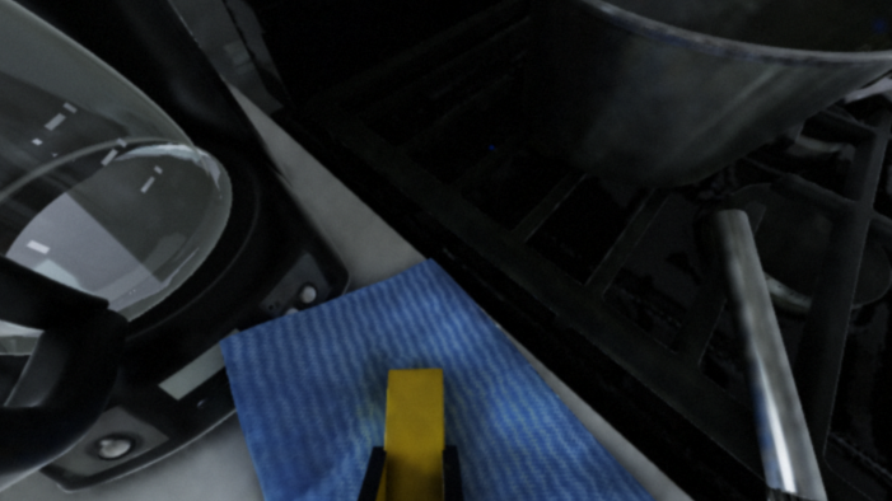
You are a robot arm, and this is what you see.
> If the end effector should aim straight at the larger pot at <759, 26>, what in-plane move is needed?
Right: 23.7 centimetres, up: 25.7 centimetres
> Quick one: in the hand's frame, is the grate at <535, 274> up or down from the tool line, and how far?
Up: 8.6 centimetres
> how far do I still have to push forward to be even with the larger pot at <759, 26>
5.7 centimetres
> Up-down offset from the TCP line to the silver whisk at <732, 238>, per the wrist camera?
Up: 10.5 centimetres
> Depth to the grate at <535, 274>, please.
16.9 centimetres
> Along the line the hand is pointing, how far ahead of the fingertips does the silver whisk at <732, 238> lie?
1.3 centimetres
